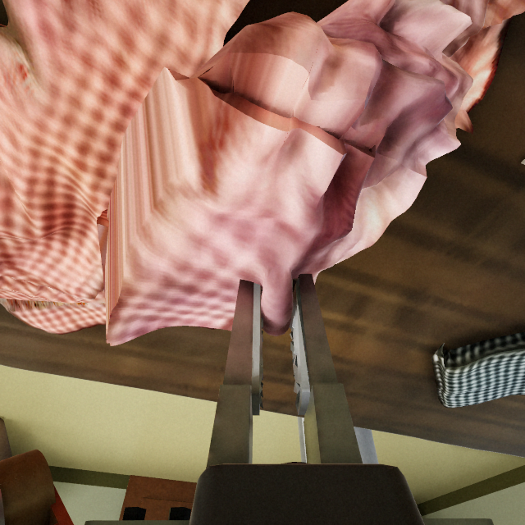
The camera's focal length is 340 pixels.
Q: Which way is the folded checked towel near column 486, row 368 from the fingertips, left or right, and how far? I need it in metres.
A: Right: 0.232 m.
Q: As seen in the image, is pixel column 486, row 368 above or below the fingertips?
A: Below.
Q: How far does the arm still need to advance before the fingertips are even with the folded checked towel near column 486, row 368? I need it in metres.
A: 0.098 m.
